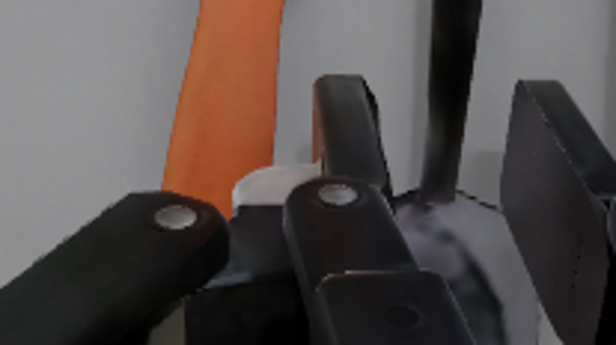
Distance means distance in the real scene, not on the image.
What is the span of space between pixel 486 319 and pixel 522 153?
0.175ft

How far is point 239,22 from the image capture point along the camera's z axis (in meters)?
0.174

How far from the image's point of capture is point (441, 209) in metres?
0.195

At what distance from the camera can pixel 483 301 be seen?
20.7 cm

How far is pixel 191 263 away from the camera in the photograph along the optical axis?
113 millimetres

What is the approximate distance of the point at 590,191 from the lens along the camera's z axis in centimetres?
13.6

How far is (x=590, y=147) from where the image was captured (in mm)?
146

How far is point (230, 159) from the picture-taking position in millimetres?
185

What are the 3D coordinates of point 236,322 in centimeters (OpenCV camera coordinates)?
(-0.8, 1.6, 12.1)

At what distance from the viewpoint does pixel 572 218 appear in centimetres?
14.2

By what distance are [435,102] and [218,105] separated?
35 mm

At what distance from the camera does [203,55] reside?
0.177 metres

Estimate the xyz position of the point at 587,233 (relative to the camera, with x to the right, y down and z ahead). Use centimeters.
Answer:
(3.3, 0.7, 13.6)

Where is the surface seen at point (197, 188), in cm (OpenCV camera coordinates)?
(-1.9, 0.3, 18.8)
